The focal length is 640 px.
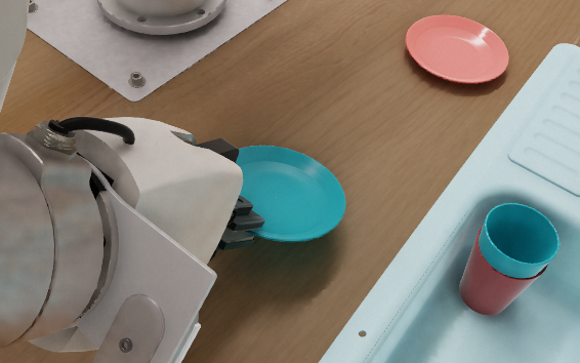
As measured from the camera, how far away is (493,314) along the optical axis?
39.7 cm

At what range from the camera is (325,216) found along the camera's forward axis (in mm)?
450

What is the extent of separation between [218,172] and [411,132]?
28.0 cm

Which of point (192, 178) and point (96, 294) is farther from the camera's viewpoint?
point (192, 178)

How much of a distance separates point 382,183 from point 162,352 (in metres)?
0.297

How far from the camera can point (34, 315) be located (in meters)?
0.226

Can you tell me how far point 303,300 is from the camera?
0.440m

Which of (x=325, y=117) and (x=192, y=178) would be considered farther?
(x=325, y=117)

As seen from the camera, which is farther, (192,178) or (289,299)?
(289,299)

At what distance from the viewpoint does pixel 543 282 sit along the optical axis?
1.351 ft

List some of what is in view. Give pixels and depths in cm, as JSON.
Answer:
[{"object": "pink plate", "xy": [439, 51], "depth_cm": 61.4}, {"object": "teal cup", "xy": [533, 239], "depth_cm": 37.5}, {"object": "red cup", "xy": [480, 296], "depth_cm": 38.3}]

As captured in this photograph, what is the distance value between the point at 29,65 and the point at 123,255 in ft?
1.211

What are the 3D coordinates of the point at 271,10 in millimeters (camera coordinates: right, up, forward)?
(-19, 170, 635)

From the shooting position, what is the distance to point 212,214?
0.321 metres

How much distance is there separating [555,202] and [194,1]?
37.5 cm

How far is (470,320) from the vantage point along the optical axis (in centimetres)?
39.5

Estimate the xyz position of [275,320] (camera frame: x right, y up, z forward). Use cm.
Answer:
(-1.0, -9.3, 42.9)

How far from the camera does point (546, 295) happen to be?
1.345 ft
